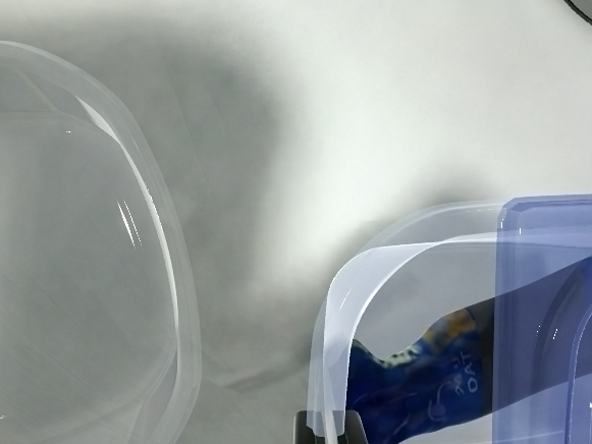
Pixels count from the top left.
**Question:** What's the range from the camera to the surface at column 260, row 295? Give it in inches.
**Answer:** 7.2 in

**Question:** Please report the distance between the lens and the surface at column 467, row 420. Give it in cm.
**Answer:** 14.1 cm

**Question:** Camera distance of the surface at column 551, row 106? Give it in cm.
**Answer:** 20.6 cm

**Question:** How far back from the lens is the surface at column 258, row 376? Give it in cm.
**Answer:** 18.4 cm

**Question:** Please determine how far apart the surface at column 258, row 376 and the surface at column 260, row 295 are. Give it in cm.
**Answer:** 3.9 cm

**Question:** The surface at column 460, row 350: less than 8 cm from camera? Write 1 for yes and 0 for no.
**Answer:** 0

